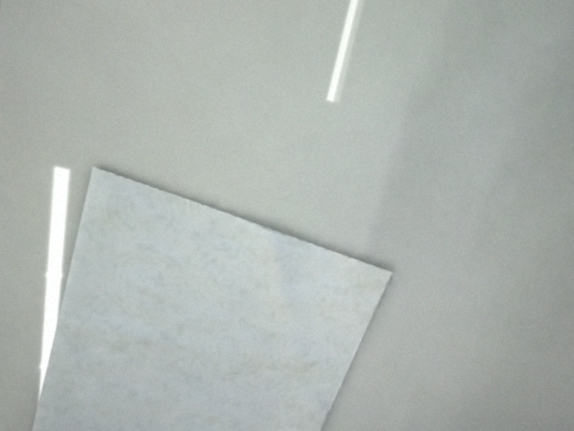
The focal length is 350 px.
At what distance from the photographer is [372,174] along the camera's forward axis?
8.04 inches

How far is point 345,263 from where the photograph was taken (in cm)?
21.4

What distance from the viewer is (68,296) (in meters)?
0.23

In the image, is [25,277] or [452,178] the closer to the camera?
[452,178]

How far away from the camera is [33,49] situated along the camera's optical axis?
7.73 inches

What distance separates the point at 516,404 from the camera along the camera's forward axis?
0.24 m

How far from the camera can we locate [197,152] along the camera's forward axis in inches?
8.08

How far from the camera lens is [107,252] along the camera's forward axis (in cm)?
21.8

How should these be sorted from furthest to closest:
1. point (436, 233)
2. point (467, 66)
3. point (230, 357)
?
point (230, 357), point (436, 233), point (467, 66)

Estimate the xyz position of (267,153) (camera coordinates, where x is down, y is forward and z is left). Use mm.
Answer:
(-35, 204, 9)

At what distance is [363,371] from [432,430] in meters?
0.07

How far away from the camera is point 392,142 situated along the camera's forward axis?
0.654ft

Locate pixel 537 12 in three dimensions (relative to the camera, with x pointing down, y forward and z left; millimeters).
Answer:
(-110, 181, -136)

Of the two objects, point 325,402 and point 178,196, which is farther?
point 325,402

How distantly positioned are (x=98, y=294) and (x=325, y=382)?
0.15m

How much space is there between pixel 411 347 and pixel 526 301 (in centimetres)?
8.3

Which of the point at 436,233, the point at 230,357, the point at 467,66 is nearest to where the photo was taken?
the point at 467,66

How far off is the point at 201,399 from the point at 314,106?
0.20m

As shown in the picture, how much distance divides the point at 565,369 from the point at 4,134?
38.2 centimetres

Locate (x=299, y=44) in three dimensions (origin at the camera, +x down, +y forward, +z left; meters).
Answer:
(-0.090, 0.190, -0.008)

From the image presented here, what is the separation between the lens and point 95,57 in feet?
0.64

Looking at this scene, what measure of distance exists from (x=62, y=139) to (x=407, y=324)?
0.762 feet
